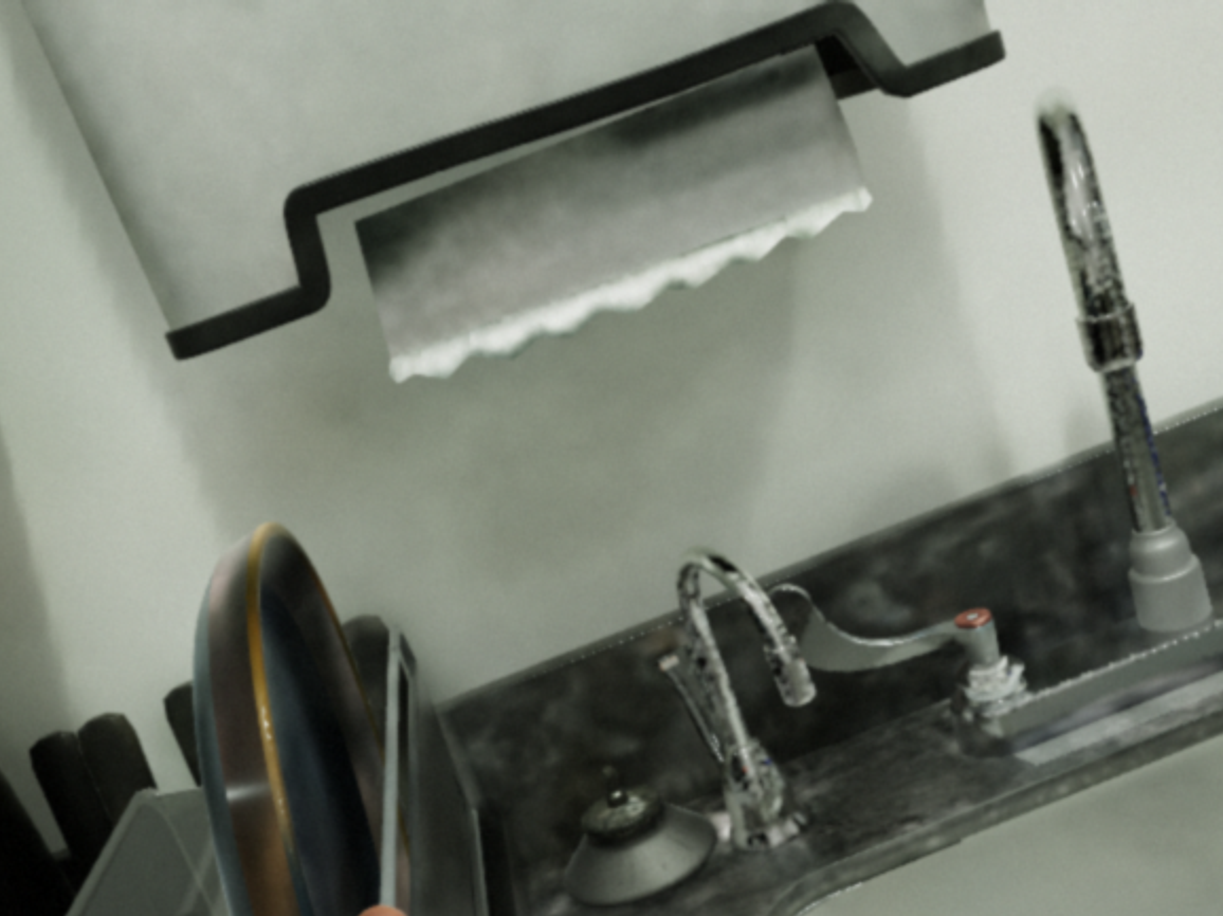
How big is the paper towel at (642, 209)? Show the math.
Real span ≈ 20.0 cm
Opposite edges: (378, 312), (848, 130)
Span in pixels = √((848 − 378)² + (312 − 130)²) = 504 px
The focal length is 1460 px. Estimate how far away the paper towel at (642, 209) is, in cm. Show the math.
Depth = focal length × real span ÷ span in pixels = 1460 × 20.0 ÷ 504 = 57.9 cm
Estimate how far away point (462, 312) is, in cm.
57.2
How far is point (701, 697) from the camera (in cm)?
74.4
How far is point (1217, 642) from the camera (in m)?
0.725
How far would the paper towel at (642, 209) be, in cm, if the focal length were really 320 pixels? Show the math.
Depth = focal length × real span ÷ span in pixels = 320 × 20.0 ÷ 504 = 12.7 cm
